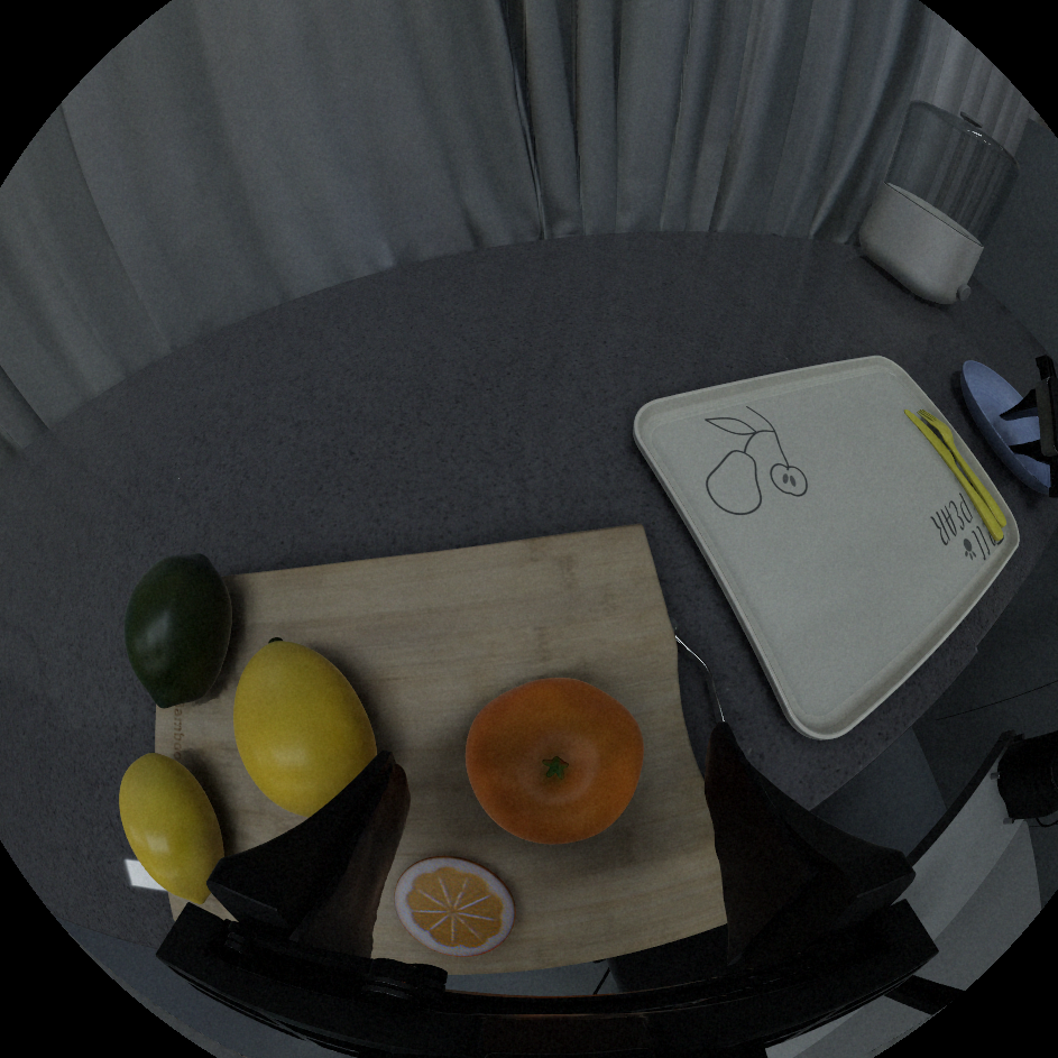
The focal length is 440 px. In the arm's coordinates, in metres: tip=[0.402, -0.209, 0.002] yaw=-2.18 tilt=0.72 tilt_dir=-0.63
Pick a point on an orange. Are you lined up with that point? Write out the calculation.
Orange: pixel (568, 774)
Going straight down, the gripper lands at: (554, 770)
Error right in the image ≈ 0.005 m
Error up in the image ≈ -0.002 m
Image right, in the arm's axes = (cos(yaw), sin(yaw)) = (cos(-2.18), sin(-2.18)) = (-0.572, -0.820)
Image up, in the arm's axes = (-sin(yaw), cos(yaw)) = (0.820, -0.572)
Move = error right × image right + error up × image up = 0.005 × (-0.572, -0.820) + (-0.002) × (0.820, -0.572) = (-0.004, -0.003) m
Target = tip + move = (0.402, -0.209) + (-0.004, -0.003) = (0.398, -0.212) m
Length of the move = √((-0.004)² + (-0.003)²) = 0.005 m
Lined up (within 0.02 m)? 0.005 < 0.02, so yes
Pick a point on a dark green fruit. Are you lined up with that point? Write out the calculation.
Dark green fruit: pixel (189, 646)
Going straight down, the gripper lands at: (554, 770)
Error right in the image ≈ -0.181 m
Error up in the image ≈ 0.034 m
Image right, in the arm's axes = (cos(yaw), sin(yaw)) = (cos(-2.18), sin(-2.18)) = (-0.572, -0.820)
Image up, in the arm's axes = (-sin(yaw), cos(yaw)) = (0.820, -0.572)
Move = error right × image right + error up × image up = -0.181 × (-0.572, -0.820) + 0.034 × (0.820, -0.572) = (0.131, 0.129) m
Target = tip + move = (0.402, -0.209) + (0.131, 0.129) = (0.533, -0.080) m
Length of the move = √(0.131² + 0.129²) = 0.184 m
Lined up (within 0.02 m)? 0.184 ≥ 0.02, so no
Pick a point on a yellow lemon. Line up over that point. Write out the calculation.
Yellow lemon: pixel (277, 736)
Going straight down, the gripper lands at: (554, 770)
Error right in the image ≈ -0.105 m
Error up in the image ≈ 0.002 m
Image right, in the arm's axes = (cos(yaw), sin(yaw)) = (cos(-2.18), sin(-2.18)) = (-0.572, -0.820)
Image up, in the arm's axes = (-sin(yaw), cos(yaw)) = (0.820, -0.572)
Move = error right × image right + error up × image up = -0.105 × (-0.572, -0.820) + 0.002 × (0.820, -0.572) = (0.062, 0.085) m
Target = tip + move = (0.402, -0.209) + (0.062, 0.085) = (0.464, -0.124) m
Length of the move = √(0.062² + 0.085²) = 0.105 m
Lined up already (within 0.02 m)? 0.105 ≥ 0.02, so no
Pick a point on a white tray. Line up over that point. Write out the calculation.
White tray: pixel (831, 506)
Going straight down, the gripper lands at: (554, 770)
Error right in the image ≈ 0.211 m
Error up in the image ≈ 0.153 m
Image right, in the arm's axes = (cos(yaw), sin(yaw)) = (cos(-2.18), sin(-2.18)) = (-0.572, -0.820)
Image up, in the arm's axes = (-sin(yaw), cos(yaw)) = (0.820, -0.572)
Move = error right × image right + error up × image up = 0.211 × (-0.572, -0.820) + 0.153 × (0.820, -0.572) = (0.005, -0.261) m
Target = tip + move = (0.402, -0.209) + (0.005, -0.261) = (0.407, -0.470) m
Length of the move = √(0.005² + (-0.261)²) = 0.261 m
Lined up already (within 0.02 m)? 0.261 ≥ 0.02, so no
